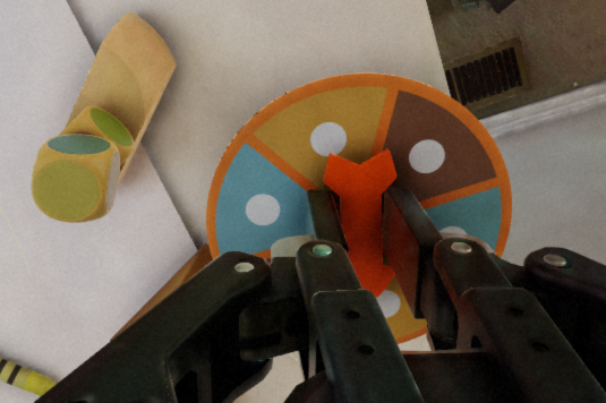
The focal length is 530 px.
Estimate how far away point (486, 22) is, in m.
1.251
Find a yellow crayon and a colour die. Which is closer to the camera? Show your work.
Yellow crayon: at (34, 386), depth ≈ 23.0 cm
Colour die: at (59, 176), depth ≈ 14.1 cm
Compare the depths: 14.1 < 23.0
Closer to the camera: colour die
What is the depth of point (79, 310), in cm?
22.6
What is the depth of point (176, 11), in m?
0.192
